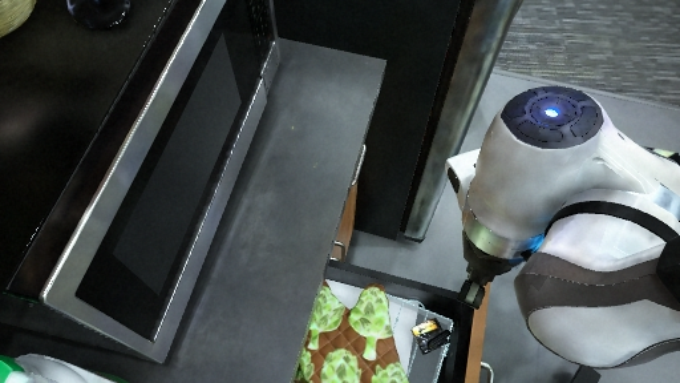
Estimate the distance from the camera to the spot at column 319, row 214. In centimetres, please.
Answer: 73.6
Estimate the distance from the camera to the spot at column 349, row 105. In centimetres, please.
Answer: 83.9
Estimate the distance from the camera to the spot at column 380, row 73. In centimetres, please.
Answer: 87.6
